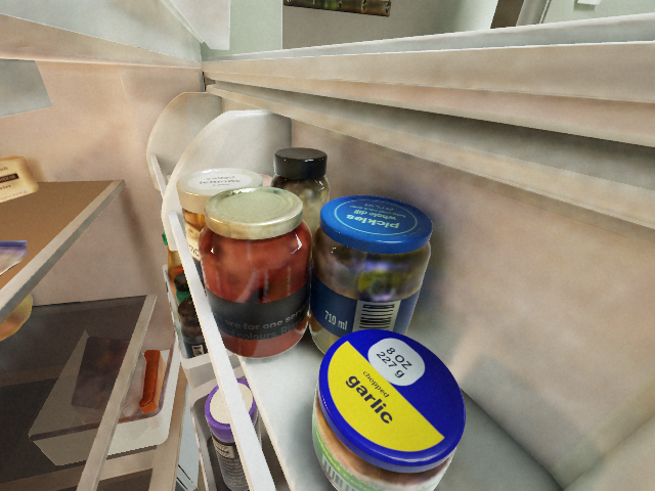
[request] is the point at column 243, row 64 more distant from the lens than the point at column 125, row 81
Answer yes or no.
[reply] no
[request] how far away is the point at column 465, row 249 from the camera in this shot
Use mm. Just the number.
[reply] 168
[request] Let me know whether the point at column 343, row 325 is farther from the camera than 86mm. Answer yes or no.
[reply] yes
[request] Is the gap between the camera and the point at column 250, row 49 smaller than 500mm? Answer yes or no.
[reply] no
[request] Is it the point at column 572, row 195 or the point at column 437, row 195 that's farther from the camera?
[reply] point at column 437, row 195
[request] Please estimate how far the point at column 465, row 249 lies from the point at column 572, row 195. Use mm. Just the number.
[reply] 67
